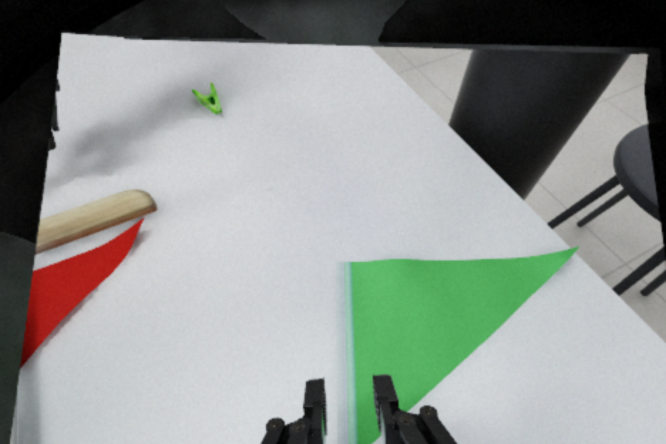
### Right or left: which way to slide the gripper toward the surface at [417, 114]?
right

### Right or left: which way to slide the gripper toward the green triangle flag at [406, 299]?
right

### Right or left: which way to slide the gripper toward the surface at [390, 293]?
right

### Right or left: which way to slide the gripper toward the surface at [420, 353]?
right

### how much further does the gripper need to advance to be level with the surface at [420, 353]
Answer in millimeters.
approx. 64mm

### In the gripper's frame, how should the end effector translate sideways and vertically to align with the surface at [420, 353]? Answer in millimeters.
55mm right and 29mm down

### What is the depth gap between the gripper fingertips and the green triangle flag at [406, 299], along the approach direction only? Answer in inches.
approx. 3.7in

